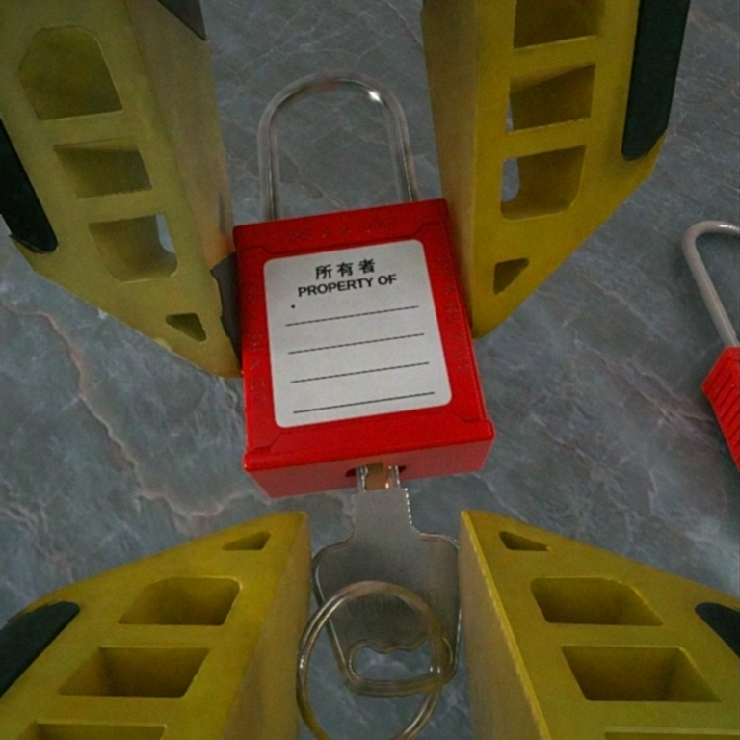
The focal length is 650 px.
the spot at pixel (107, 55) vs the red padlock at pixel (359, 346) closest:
the spot at pixel (107, 55)
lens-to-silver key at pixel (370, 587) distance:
9 cm
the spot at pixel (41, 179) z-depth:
8 cm
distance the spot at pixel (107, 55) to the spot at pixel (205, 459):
14 cm
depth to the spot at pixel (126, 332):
22 cm
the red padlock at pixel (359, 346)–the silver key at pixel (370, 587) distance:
4 cm
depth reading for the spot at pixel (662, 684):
6 cm
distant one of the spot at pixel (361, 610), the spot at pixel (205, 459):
the spot at pixel (205, 459)
